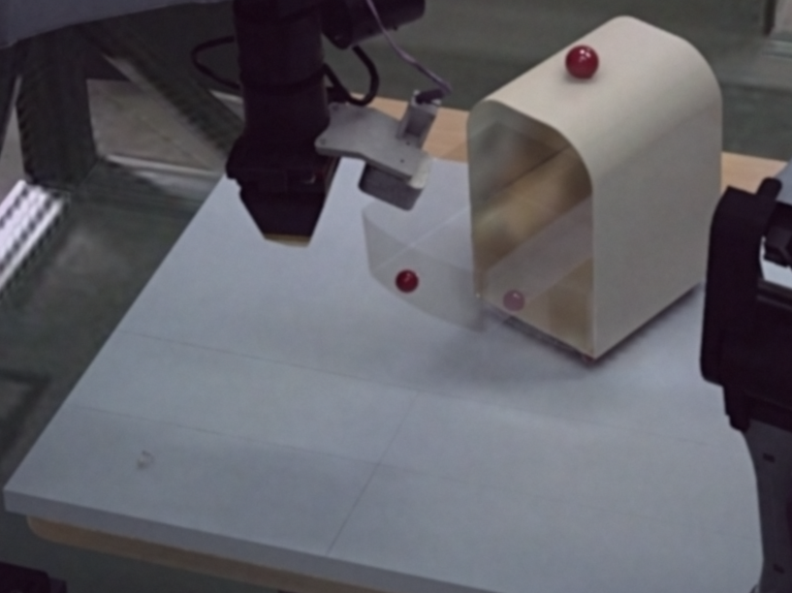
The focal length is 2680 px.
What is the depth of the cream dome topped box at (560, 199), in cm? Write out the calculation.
Physical size ≈ 21.1 cm
Edge pixels: (486, 97), (647, 319)
Apparent size = √((647 − 486)² + (319 − 97)²) = 274 px
Depth = focal length × physical size / apparent size = 2680 × 21.1 / 274 = 206.4 cm
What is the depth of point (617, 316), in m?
2.007
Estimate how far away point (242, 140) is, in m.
1.816
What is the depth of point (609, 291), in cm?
198.5
